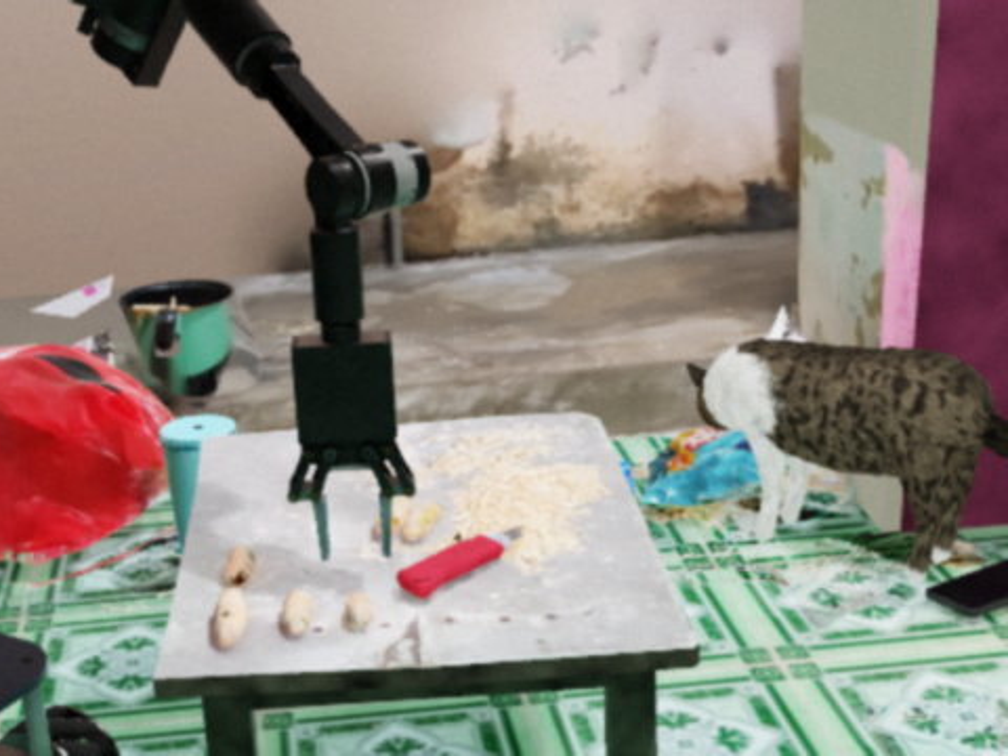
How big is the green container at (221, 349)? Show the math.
Real span: about 19.2 cm
Edge pixels: (143, 357), (246, 317)
Apparent span = sqrt((246 - 143)^2 + (357 - 317)^2) = 110 px
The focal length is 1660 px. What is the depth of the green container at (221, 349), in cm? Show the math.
Distance = focal length * real span / apparent span = 1660 * 19.2 / 110 = 289.7 cm
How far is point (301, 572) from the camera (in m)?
1.706
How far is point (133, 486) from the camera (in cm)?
245.4
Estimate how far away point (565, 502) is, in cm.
182.3
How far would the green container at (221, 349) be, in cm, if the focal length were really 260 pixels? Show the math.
Distance = focal length * real span / apparent span = 260 * 19.2 / 110 = 45.4 cm
